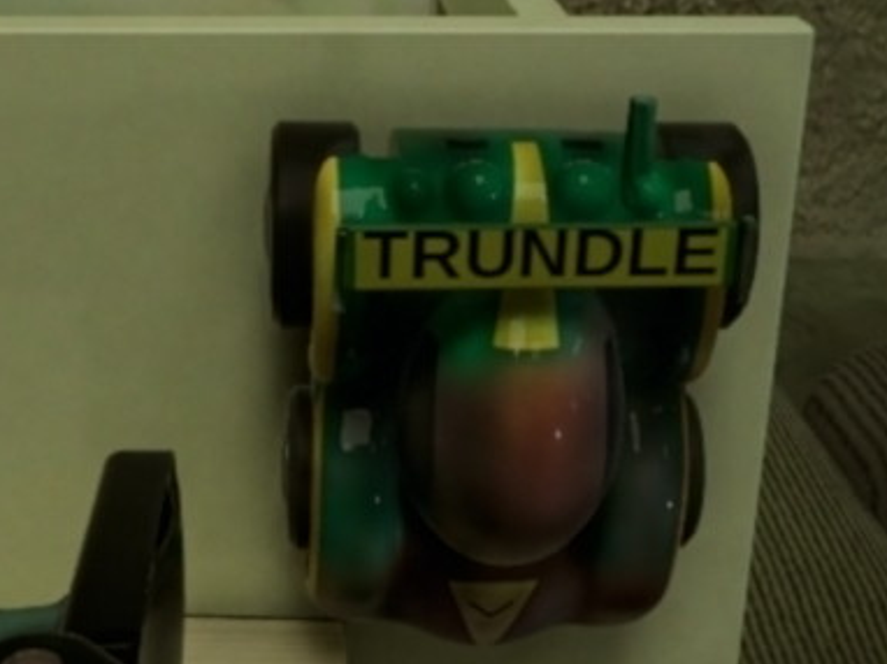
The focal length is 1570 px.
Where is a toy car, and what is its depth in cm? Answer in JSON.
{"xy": [549, 302], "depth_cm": 19.5}
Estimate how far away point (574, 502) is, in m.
0.200
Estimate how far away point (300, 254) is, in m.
0.205
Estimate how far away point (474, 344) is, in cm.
19.4
